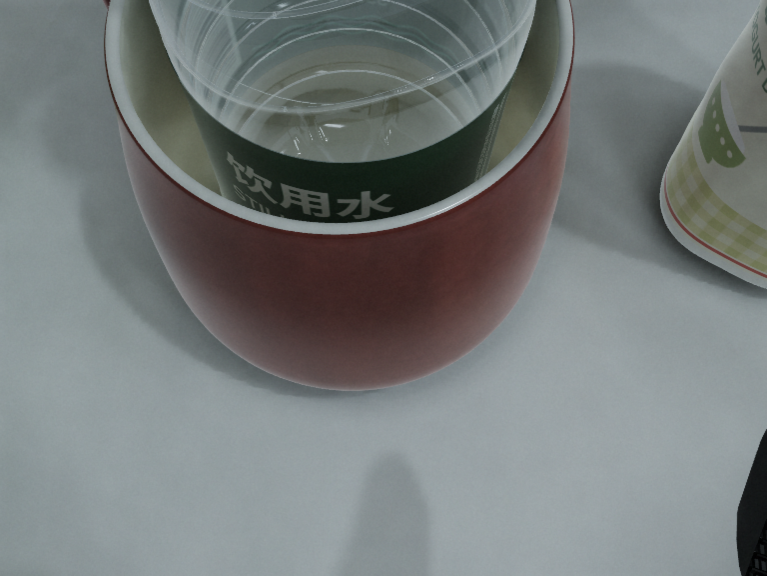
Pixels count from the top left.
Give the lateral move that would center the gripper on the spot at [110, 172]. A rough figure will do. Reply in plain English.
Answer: Should be 7 centimetres left.
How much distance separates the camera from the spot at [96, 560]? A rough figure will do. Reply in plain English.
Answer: 20 centimetres from the camera.
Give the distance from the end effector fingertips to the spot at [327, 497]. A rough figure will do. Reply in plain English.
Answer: About 11 centimetres from the spot at [327, 497].
